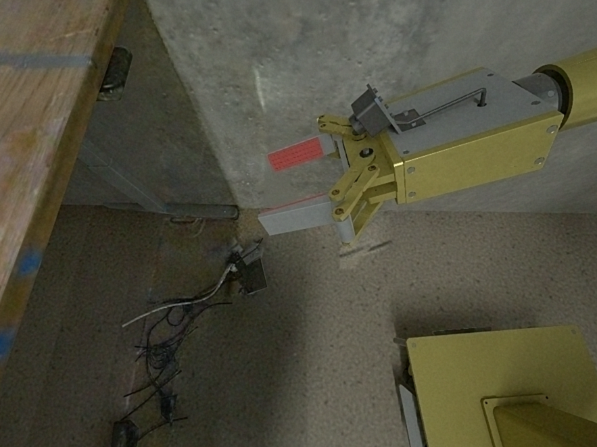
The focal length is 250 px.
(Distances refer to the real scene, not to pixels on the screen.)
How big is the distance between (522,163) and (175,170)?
0.933 m

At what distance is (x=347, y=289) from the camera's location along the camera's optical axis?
41.24 inches

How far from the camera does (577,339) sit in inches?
28.80

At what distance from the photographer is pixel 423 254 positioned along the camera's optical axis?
1105mm

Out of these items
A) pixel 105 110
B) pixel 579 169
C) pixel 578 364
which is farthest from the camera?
pixel 579 169

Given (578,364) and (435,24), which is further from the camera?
(578,364)

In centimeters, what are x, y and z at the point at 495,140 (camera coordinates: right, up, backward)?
(12.1, 5.1, -16.0)

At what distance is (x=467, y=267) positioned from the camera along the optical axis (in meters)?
1.087

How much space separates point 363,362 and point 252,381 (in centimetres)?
43.1

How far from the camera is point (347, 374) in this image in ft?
3.067

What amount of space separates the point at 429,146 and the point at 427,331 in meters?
1.044

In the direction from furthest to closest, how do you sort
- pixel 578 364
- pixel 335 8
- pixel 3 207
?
pixel 578 364 → pixel 335 8 → pixel 3 207

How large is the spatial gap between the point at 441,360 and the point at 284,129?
781 mm

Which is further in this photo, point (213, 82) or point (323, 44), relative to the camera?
point (213, 82)

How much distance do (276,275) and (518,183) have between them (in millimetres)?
976

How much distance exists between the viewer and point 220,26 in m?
0.445

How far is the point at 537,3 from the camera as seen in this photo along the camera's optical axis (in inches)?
16.58

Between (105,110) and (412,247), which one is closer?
(105,110)

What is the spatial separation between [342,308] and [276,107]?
0.788 m

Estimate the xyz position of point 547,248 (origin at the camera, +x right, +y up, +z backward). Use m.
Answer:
(1.079, -0.113, -1.122)

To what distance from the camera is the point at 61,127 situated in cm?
25.9

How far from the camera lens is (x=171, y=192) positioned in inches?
41.00

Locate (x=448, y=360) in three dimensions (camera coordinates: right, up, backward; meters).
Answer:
(0.422, -0.389, -0.707)
